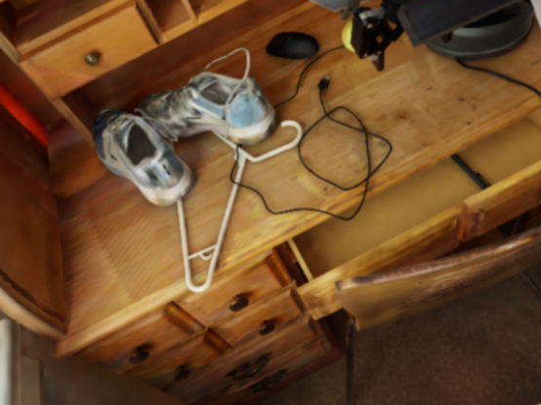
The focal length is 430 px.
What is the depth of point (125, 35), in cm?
69.9
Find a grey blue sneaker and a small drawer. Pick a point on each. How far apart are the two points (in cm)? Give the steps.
Grey blue sneaker: pixel (131, 148), depth: about 79.5 cm
Small drawer: pixel (75, 60), depth: about 69.7 cm
Gap in the image plane: about 15.2 cm
Depth gap = 79.5 - 69.7 = 9.8 cm
Straight-line distance = sqrt(gap in the image plane^2 + depth gap^2) = sqrt(15.2^2 + 9.8^2) = 18.1 cm
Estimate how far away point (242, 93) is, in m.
0.670
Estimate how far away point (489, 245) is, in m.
0.471
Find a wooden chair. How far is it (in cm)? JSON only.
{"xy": [371, 294], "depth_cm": 55.1}
